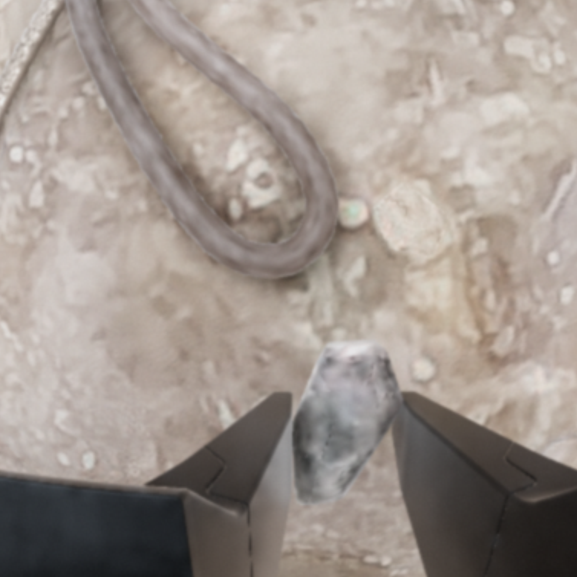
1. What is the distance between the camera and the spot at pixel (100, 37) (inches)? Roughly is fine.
6 in
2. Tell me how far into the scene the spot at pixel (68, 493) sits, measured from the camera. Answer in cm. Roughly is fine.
3 cm
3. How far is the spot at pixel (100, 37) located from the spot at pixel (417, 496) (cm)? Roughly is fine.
16 cm
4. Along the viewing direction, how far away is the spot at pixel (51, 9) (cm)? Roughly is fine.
16 cm
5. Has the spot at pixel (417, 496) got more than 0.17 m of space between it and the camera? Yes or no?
No
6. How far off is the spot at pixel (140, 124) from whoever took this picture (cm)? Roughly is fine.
15 cm
